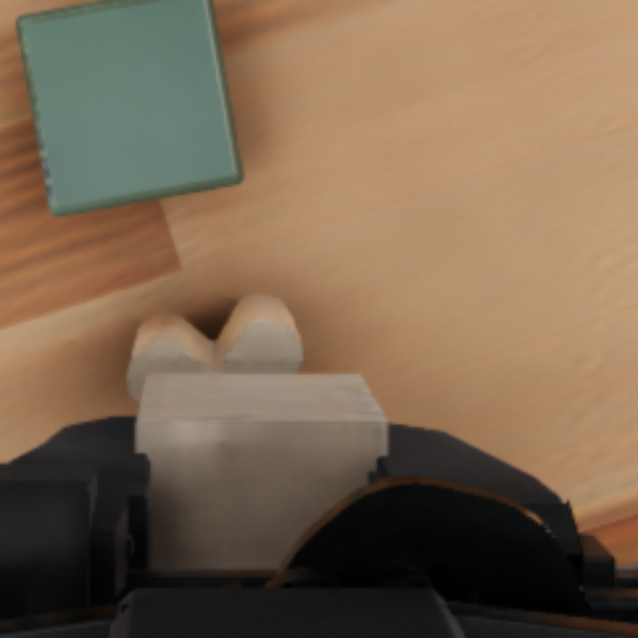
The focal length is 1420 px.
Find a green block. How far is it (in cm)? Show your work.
Location: (117, 112)
Endpoints: (32, 117), (226, 82)
Size in pixels = √((226 − 32)² + (117 − 82)²) = 197 px
Physical size ≈ 2.8 cm
Distance from the camera = focal length × physical size ÷ size in pixels = 1420 × 2.8 ÷ 197 = 20.2 cm
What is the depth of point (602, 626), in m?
0.12
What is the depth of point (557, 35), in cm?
23.3
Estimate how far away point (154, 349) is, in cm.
20.8
